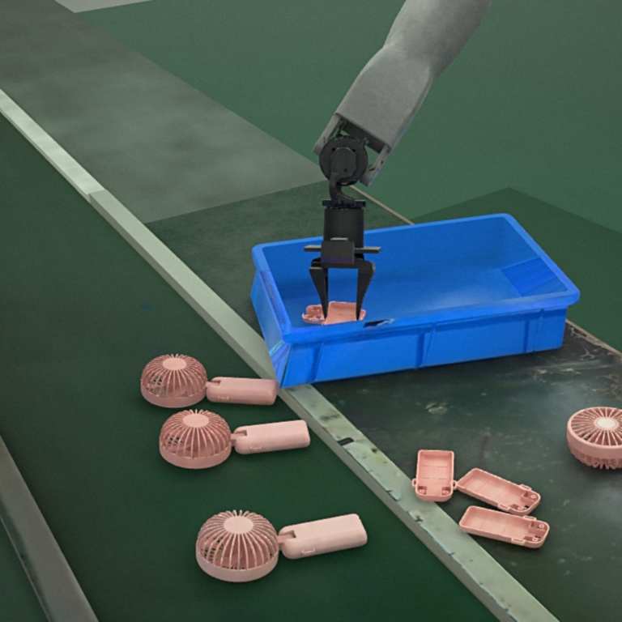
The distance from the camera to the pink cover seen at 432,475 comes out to 1.41 meters.
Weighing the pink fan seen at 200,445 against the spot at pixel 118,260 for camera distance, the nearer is the pink fan seen at 200,445.
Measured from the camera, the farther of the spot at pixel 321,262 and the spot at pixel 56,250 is the spot at pixel 56,250.
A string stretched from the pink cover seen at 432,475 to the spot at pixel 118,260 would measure 0.83 meters.
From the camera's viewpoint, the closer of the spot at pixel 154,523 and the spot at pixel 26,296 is the spot at pixel 154,523.
